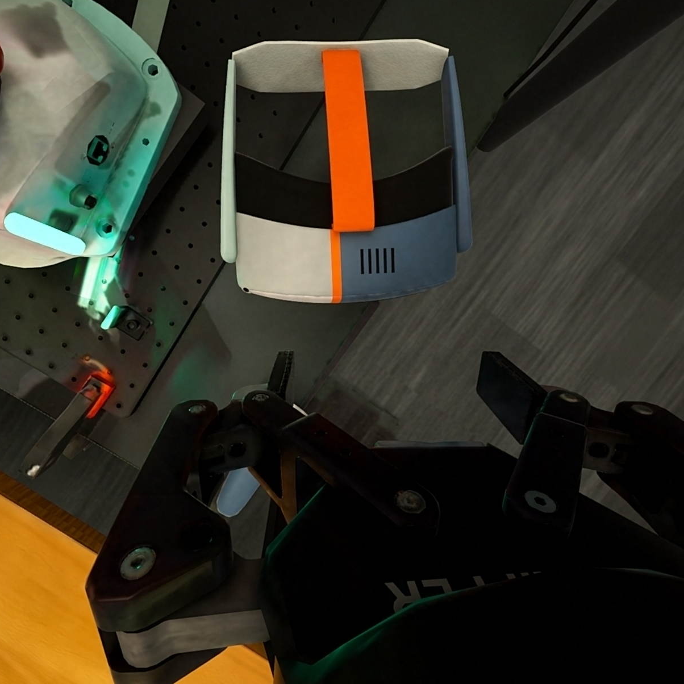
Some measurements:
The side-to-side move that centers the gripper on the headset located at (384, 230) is 12 millimetres right.
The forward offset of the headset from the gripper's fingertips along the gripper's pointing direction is 77 millimetres.
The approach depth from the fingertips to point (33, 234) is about 88 millimetres.
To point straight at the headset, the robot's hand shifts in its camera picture up.
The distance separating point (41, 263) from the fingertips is 301 millimetres.
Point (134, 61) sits 308 millimetres from the gripper's fingertips.
